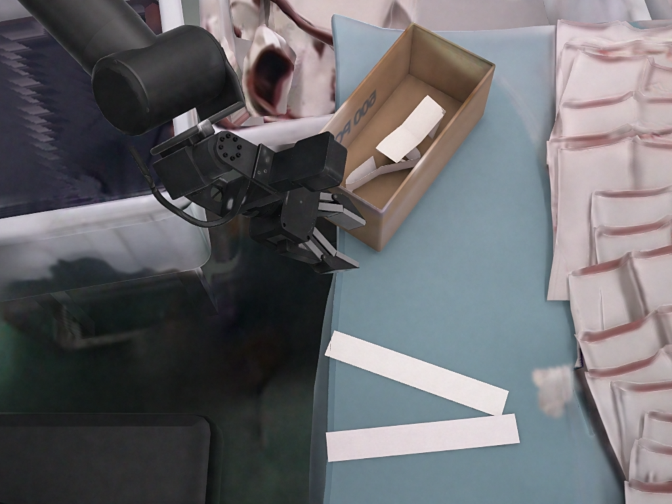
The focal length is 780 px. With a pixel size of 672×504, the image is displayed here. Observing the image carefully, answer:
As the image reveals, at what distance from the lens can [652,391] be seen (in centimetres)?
90.3

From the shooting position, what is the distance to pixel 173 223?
1.28 metres

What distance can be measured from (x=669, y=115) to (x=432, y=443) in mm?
545

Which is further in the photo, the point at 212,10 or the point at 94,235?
the point at 212,10

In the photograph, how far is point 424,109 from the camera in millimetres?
1081

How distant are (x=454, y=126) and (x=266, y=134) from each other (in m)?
0.43

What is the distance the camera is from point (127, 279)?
4.844ft

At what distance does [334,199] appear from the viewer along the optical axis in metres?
0.88

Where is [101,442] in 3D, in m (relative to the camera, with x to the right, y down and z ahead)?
(-0.476, 0.387, 1.581)

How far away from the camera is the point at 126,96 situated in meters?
0.71

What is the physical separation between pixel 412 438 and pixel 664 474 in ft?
0.93

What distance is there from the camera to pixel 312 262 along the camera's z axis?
33.66 inches

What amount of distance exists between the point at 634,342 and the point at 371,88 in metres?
0.47

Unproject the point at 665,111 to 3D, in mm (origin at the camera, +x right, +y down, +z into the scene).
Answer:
(446, -190, 1053)

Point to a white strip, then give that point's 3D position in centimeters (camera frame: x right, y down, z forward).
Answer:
(361, 447), at (3.1, 23.7, 94.4)

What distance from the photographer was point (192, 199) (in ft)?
2.66

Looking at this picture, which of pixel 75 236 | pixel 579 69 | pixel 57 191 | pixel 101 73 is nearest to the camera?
pixel 101 73

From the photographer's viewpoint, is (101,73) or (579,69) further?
(579,69)
